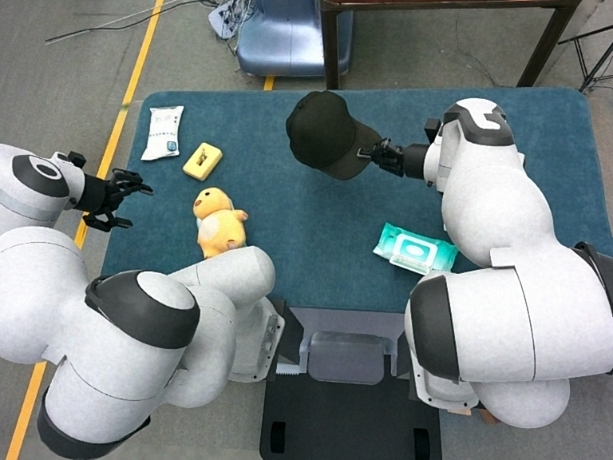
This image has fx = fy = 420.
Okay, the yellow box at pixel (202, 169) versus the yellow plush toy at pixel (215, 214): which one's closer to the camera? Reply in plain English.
The yellow plush toy is the nearer one.
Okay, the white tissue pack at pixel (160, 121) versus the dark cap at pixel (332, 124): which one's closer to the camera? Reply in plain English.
The dark cap is the nearer one.
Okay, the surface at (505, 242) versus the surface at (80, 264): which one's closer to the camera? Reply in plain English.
The surface at (505, 242) is the nearer one.
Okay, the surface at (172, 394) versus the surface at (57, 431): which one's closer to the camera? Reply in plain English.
The surface at (57, 431) is the nearer one.
